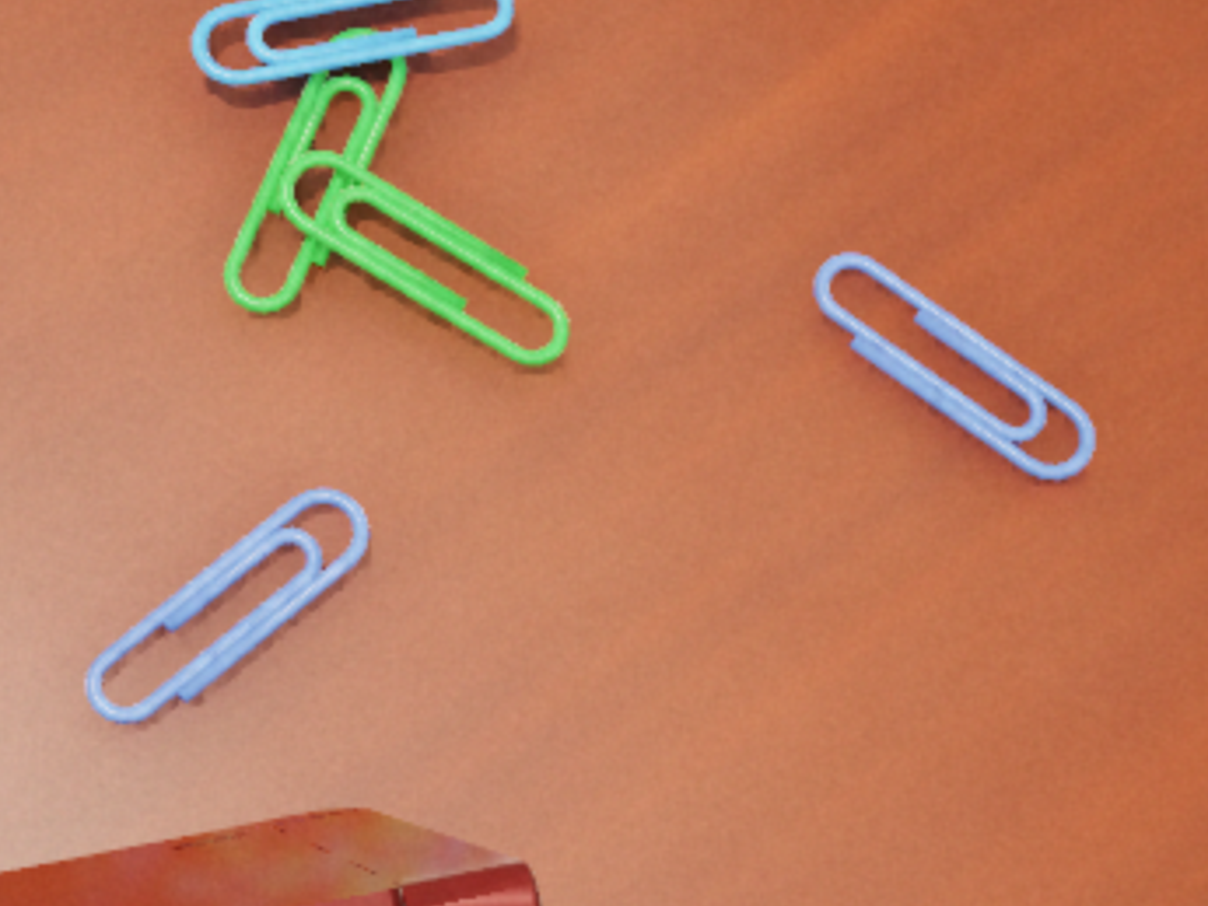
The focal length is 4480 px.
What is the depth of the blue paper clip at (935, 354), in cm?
37.9
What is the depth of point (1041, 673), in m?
0.37
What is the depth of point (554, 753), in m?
0.37
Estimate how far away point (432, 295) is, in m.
0.38
